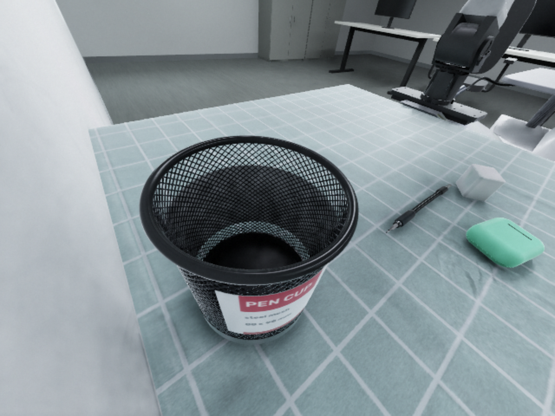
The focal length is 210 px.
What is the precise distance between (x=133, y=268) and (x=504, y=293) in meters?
0.30

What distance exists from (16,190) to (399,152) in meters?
0.39

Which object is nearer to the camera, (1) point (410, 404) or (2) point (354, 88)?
(1) point (410, 404)

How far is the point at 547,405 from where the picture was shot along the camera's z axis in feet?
0.40

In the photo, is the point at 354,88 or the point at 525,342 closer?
the point at 525,342

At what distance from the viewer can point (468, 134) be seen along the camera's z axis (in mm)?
407

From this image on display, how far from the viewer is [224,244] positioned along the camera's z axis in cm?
17.2

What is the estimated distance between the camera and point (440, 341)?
0.466 feet

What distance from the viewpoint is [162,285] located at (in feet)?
0.50

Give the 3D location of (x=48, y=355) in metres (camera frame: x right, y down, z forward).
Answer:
(-0.059, 0.038, 0.054)

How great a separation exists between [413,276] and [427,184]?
15.8 cm

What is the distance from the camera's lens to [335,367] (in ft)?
0.42

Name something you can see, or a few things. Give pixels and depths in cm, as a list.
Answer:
- black mesh pen holder (240, 304): 8.1 cm
- white block (481, 190): 24.9 cm
- mint earphone case (514, 252): 17.9 cm
- thin black double-ended screwdriver (401, 220): 21.0 cm

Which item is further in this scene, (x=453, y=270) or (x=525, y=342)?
(x=453, y=270)

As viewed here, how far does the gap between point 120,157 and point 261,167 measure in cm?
22.8

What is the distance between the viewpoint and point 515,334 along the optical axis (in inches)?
5.89

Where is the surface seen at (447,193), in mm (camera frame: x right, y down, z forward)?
(214, -18, 265)

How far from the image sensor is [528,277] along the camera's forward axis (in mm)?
185
